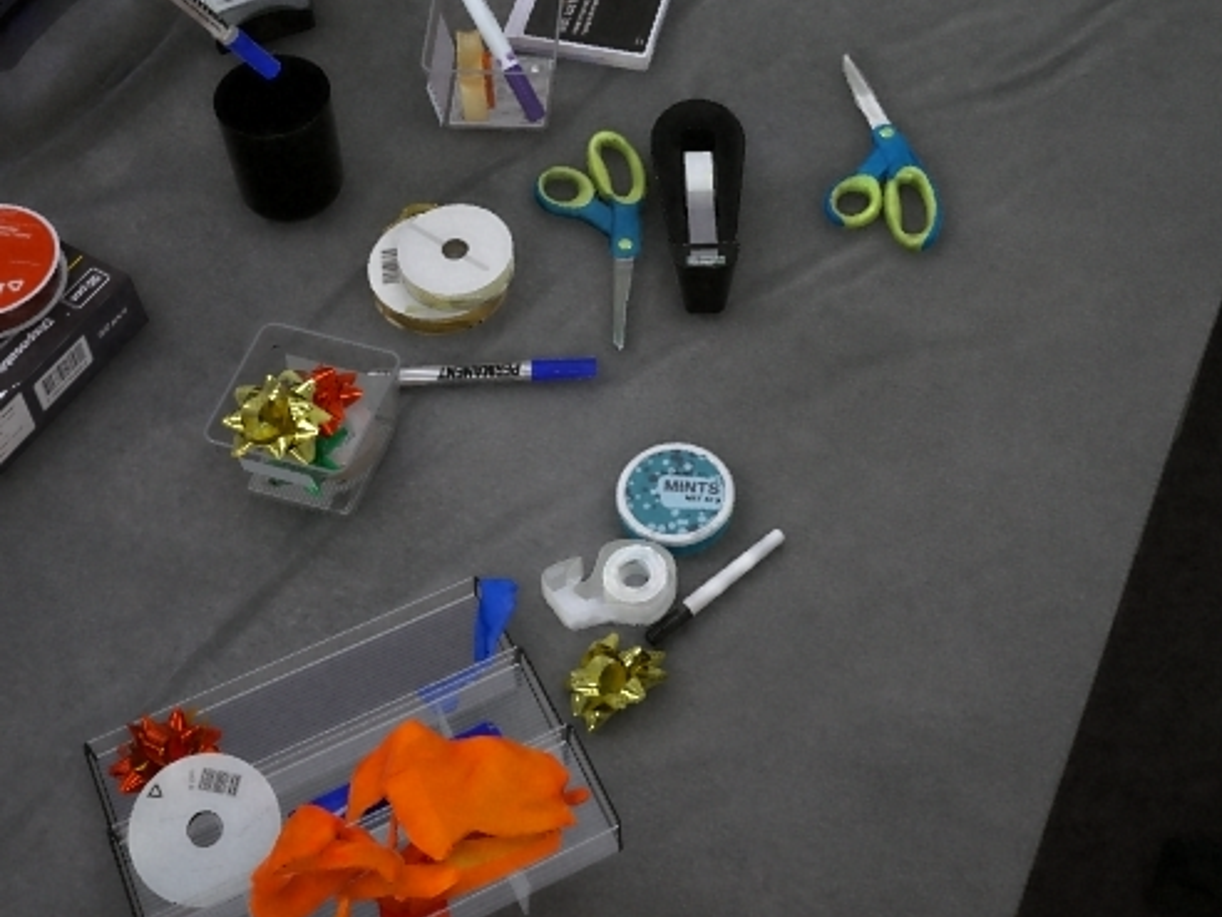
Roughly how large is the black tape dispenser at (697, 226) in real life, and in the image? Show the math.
Physical size: about 16.6 cm
Edges: (697, 99), (697, 315)
Apparent size = 315 - 99 = 216 px
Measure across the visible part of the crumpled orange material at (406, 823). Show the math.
Physical size: about 17.6 cm
Edges: (249, 904), (546, 753)
Apparent size = sqrt((546 - 249)^2 + (904 - 753)^2) = 333 px
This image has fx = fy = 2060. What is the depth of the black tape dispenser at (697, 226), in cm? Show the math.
Depth = focal length * physical size / apparent size = 2060 * 16.6 / 216 = 158.3 cm
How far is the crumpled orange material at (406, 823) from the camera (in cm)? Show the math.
Depth = focal length * physical size / apparent size = 2060 * 17.6 / 333 = 108.9 cm
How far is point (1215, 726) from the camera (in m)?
2.079
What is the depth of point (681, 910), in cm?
121.0
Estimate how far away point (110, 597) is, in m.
1.332
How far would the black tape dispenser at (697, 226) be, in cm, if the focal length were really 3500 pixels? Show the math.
Depth = focal length * physical size / apparent size = 3500 * 16.6 / 216 = 269.0 cm
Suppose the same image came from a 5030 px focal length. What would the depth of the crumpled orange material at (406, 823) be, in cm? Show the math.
Depth = focal length * physical size / apparent size = 5030 * 17.6 / 333 = 265.8 cm
